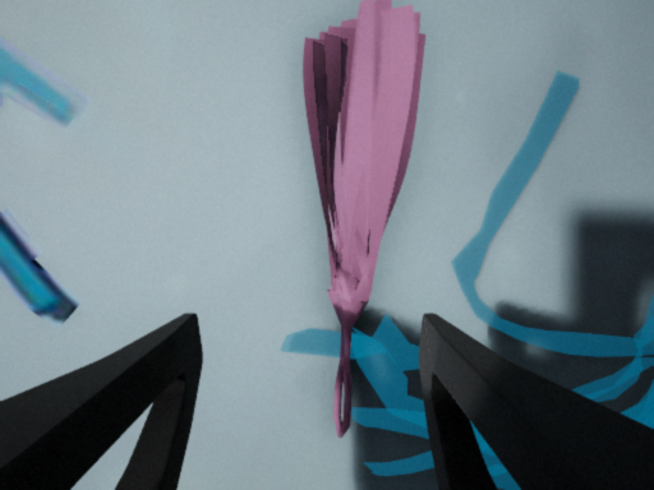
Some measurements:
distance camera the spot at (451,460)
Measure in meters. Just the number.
0.100
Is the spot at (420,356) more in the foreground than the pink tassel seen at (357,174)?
yes
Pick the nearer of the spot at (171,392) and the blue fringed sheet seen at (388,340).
spot at (171,392)
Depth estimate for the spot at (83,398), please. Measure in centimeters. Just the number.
7.0
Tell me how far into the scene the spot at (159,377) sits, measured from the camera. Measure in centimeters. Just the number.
9.4
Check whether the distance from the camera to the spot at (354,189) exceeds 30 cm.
no
